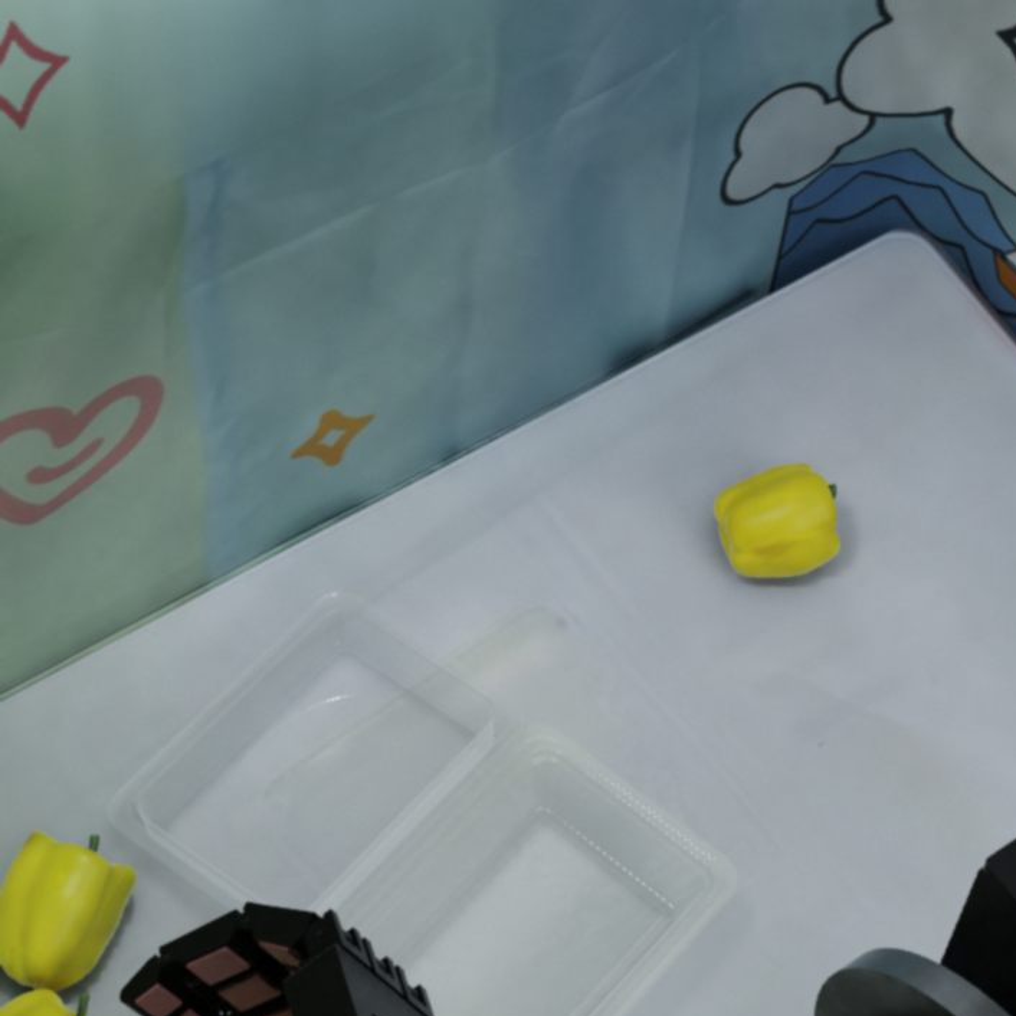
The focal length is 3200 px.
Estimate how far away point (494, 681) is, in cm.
212.5
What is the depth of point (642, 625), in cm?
216.0
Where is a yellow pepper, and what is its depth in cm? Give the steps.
Location: (41, 918)
Endpoints: (20, 984), (94, 834)
Size in pixels = sqrt((94 - 20)^2 + (984 - 834)^2) = 167 px
True size ≈ 10.1 cm
Distance = focal length * true size / size in pixels = 3200 * 10.1 / 167 = 193.5 cm
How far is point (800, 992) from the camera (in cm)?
203.4
